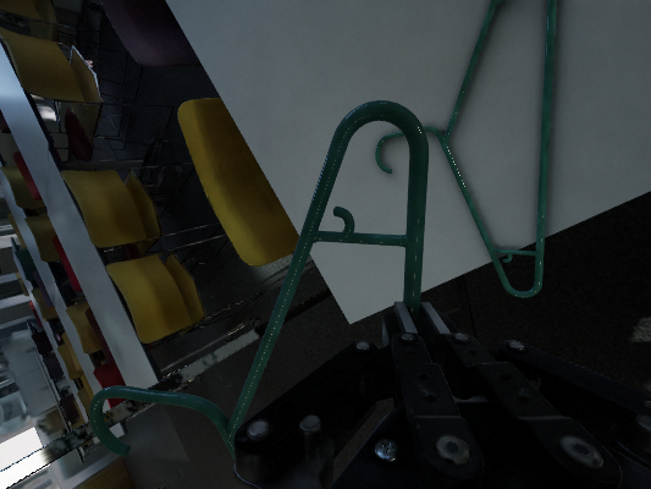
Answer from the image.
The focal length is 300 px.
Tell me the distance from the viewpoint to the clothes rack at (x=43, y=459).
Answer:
43.3 centimetres
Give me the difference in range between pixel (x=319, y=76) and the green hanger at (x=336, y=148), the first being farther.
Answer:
37.8 centimetres
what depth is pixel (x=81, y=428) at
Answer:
46.6 centimetres
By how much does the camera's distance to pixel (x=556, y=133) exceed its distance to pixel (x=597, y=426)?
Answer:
24.6 centimetres
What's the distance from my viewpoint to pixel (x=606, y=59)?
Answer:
29.0 centimetres
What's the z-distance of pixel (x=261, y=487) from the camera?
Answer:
7.1 centimetres
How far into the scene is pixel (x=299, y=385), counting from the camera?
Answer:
9.3 centimetres
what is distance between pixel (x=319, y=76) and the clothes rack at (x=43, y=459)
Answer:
68.9 centimetres
